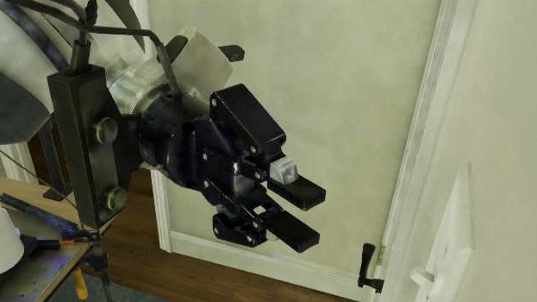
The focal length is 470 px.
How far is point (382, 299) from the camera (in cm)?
69.0
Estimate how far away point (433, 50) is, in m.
1.32
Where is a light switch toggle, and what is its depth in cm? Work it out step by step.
Position in the image: (419, 273)
Opposite edges: (414, 268), (431, 286)
Size in the image = sqrt((431 - 414)**2 + (286 - 268)**2) = 25 px
True size ~ 1.4 cm
Distance from the camera = focal length * true size / size in the image = 470 * 1.4 / 25 = 26.3 cm
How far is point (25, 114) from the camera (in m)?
0.39
